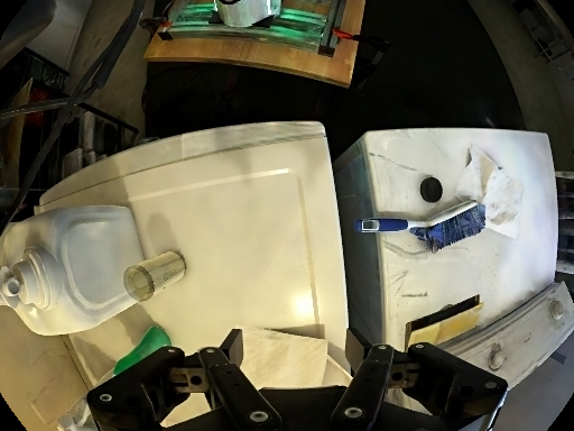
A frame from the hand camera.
[request] Estimate how far from the lens the yellowish rectangular strip seen at (443, 327) is. Give it in cm.
[reply] 39
[request] what is distance of the dark round cap seen at (435, 190) to the camera
Give it in cm.
[reply] 39
[request] Find how much deeper the spot at pixel (272, 101) is than the crumpled white tissue seen at (485, 190) in this image. Give it in cm.
[reply] 94
